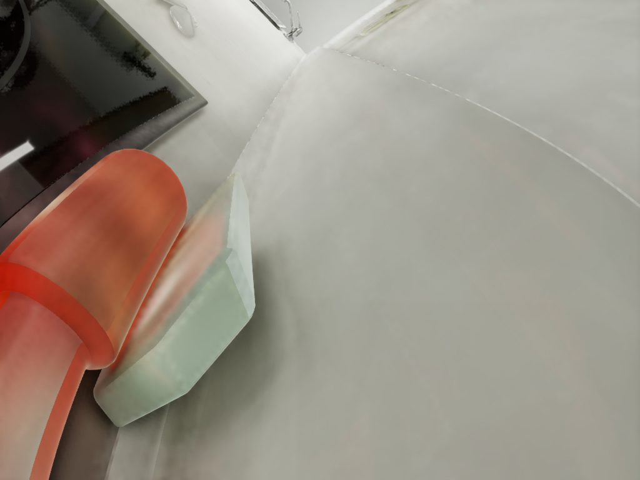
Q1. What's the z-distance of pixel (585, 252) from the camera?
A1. 3cm.

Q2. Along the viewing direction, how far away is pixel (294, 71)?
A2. 70cm.

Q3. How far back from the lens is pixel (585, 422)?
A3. 2cm.

